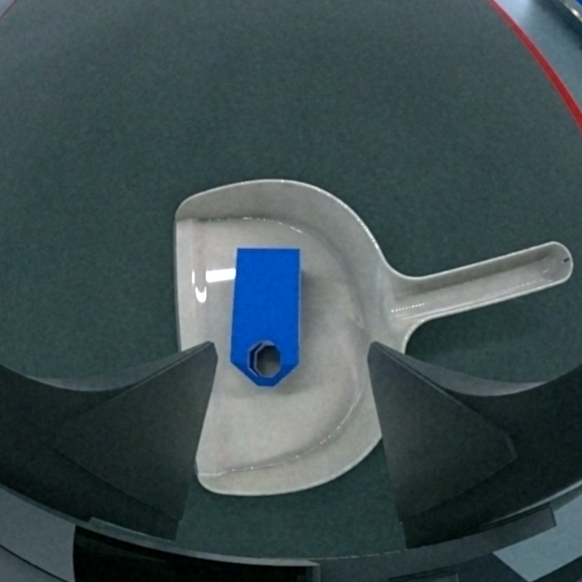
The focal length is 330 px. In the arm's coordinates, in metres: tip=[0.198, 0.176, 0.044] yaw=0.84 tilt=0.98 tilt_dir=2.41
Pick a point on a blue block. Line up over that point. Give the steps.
Blue block: at (271, 305)
Going straight down, the gripper lands at: (295, 355)
Error right in the picture ≈ -0.016 m
Error up in the picture ≈ 0.033 m
Picture right, in the arm's axes = (cos(yaw), sin(yaw)) = (cos(0.84), sin(0.84)) = (0.667, 0.745)
Picture up, in the arm's axes = (-sin(yaw), cos(yaw)) = (-0.745, 0.667)
Move = error right × picture right + error up × picture up = -0.016 × (0.667, 0.745) + 0.033 × (-0.745, 0.667) = (-0.035, 0.010) m
Goal = tip + move = (0.198, 0.176) + (-0.035, 0.010) = (0.163, 0.186) m
Distance to move = √((-0.035)² + 0.010²) = 0.036 m
Lined up to begin with (within 0.02 m)? 0.036 ≥ 0.02, so no
